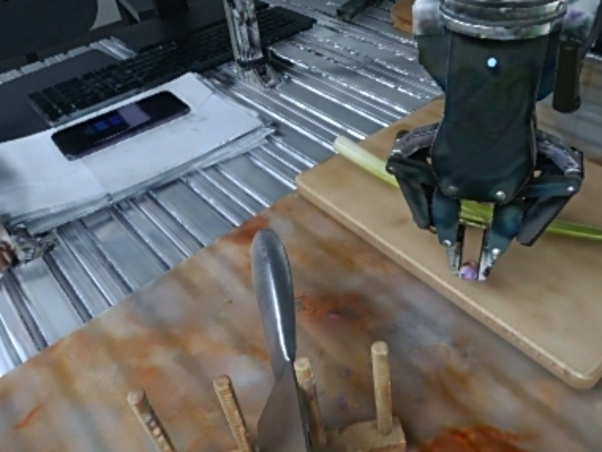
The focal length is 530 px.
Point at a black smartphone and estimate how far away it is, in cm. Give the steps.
Location: (135, 124)
Opposite edges: (58, 148), (181, 99)
Apparent size = √((181 - 58)² + (148 - 99)²) = 132 px
Physical size ≈ 16.4 cm
Distance = focal length × physical size / apparent size = 530 × 16.4 / 132 = 65.8 cm
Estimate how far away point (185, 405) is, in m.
0.389
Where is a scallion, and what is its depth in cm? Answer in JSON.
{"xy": [553, 228], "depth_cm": 45.8}
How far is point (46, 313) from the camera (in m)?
0.471
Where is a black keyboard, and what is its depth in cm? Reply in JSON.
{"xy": [117, 82], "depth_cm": 77.0}
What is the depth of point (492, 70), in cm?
27.7
